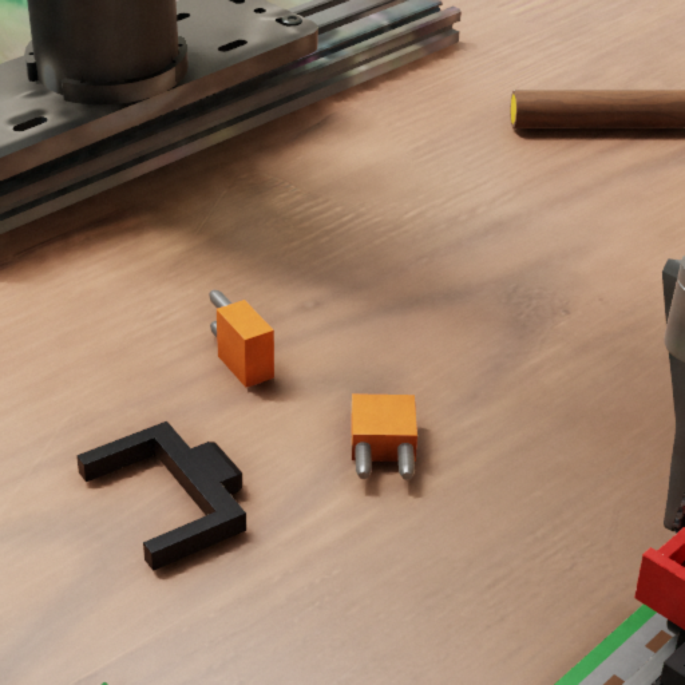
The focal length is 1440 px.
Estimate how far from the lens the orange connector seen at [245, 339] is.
508 mm from the camera.
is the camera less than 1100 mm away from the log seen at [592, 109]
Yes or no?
Yes
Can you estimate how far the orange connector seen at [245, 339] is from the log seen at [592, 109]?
Somewhere around 248 mm.
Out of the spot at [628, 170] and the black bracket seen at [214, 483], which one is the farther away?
I think the spot at [628, 170].
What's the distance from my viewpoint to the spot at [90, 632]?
428 mm.
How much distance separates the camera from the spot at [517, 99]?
Looks like 672 mm.
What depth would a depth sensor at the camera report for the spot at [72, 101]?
The camera is 603 mm from the spot at [72, 101].
